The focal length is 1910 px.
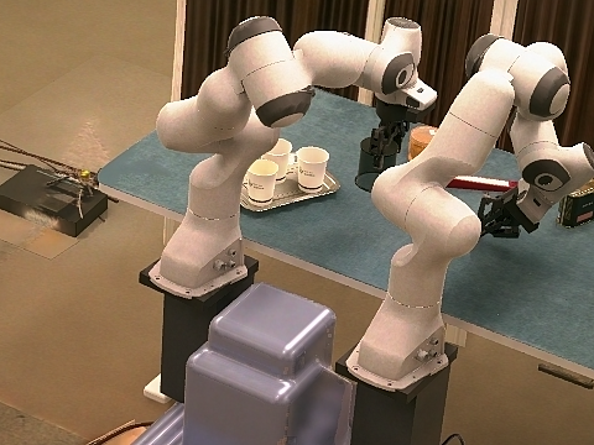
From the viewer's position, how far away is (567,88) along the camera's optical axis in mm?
3728

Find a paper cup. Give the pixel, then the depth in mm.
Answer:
[309, 162], 4469 mm

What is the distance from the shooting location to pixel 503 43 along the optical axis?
12.345 ft

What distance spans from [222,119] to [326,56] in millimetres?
241

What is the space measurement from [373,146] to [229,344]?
0.547 meters

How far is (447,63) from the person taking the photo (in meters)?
4.931

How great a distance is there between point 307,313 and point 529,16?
1133 millimetres

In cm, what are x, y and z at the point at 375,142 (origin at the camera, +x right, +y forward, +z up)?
(16.9, 411.1, 17.1)

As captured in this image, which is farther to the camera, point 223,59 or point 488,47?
point 223,59

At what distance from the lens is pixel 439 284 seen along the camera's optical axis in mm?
3803

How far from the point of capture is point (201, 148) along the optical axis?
393.2 centimetres

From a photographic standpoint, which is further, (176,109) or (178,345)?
(178,345)

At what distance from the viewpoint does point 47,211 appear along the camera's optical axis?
553.8 cm

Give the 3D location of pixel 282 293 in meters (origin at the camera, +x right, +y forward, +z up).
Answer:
(-0.030, 4.044, -0.150)

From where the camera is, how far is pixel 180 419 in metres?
4.251

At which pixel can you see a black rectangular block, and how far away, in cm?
(35, 204), 556.6 cm

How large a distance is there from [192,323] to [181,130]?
486 mm

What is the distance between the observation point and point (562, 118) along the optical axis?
4902 millimetres

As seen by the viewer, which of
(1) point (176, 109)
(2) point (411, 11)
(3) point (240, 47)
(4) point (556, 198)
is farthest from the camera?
(2) point (411, 11)
